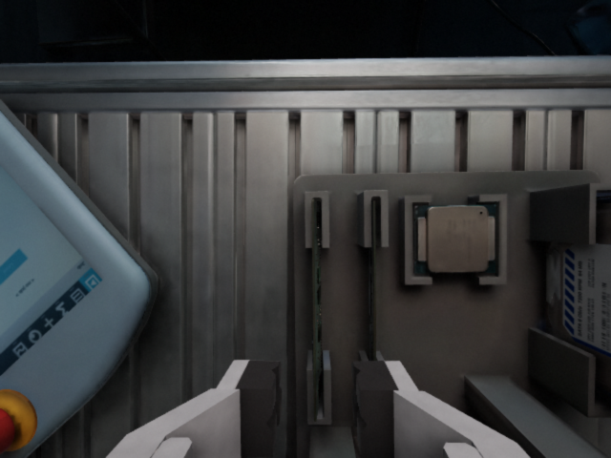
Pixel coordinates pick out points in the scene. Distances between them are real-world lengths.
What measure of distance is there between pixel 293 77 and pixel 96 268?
18.1cm

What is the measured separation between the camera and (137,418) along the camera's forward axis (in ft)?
0.70

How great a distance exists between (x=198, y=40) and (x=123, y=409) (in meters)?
1.24

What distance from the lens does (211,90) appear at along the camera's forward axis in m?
0.21

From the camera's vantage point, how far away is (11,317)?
163 millimetres

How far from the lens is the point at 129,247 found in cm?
16.7

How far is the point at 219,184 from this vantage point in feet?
0.64

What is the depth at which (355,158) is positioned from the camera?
19.1cm

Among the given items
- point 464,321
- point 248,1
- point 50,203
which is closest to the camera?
point 50,203

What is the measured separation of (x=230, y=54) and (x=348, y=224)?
1124 millimetres

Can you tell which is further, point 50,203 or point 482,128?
point 482,128

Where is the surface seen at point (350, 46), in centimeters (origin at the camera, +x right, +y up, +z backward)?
(17.4, 70.1, -100.5)

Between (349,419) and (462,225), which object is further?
(349,419)

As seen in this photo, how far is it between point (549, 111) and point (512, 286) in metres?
0.13

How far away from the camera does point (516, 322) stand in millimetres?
182

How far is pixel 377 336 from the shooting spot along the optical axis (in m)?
0.19

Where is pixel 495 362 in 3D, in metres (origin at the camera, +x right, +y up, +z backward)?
(0.132, -0.093, -0.183)
